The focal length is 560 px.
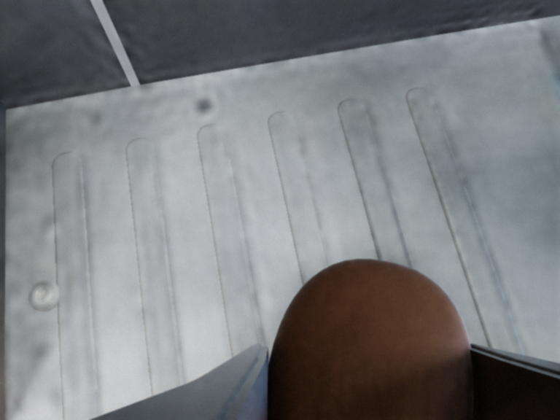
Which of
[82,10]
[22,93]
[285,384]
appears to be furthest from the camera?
[22,93]

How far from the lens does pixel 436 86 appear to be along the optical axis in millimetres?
145

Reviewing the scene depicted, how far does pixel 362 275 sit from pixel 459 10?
0.087 meters

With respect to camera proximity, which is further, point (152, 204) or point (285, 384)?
point (152, 204)

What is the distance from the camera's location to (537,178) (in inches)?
5.31

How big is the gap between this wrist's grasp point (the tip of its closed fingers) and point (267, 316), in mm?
30

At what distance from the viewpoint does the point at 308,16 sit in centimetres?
13.5

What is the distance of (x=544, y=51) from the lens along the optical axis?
14.9 cm

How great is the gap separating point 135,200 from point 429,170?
7.2 centimetres

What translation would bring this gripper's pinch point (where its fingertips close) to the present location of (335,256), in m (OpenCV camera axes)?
(0.000, -0.017, 0.030)

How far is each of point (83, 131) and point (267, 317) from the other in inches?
2.63

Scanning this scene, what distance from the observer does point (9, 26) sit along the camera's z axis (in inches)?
4.72

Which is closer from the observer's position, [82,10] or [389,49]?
[82,10]

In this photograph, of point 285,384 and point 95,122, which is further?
point 95,122

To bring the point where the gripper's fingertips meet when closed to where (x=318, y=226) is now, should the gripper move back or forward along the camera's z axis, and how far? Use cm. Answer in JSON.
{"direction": "forward", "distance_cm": 3.2}

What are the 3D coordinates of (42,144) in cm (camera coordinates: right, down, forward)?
(-6.0, -1.7, 14.0)

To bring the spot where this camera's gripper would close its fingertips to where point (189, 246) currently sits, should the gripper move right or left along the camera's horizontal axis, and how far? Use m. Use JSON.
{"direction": "left", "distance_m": 0.034}

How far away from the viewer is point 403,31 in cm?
14.7

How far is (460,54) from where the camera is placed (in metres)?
0.148

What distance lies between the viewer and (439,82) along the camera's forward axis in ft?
0.476

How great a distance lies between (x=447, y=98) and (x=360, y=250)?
48mm

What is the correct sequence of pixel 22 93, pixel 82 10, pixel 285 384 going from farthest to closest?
pixel 22 93
pixel 82 10
pixel 285 384

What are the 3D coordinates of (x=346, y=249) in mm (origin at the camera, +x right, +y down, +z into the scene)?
(15, 9, 129)

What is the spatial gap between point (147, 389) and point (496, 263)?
0.270 ft

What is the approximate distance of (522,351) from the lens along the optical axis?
0.120 m

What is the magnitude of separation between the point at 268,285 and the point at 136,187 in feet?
0.132

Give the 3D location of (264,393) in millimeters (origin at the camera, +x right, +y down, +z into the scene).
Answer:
(-2, 25, 76)
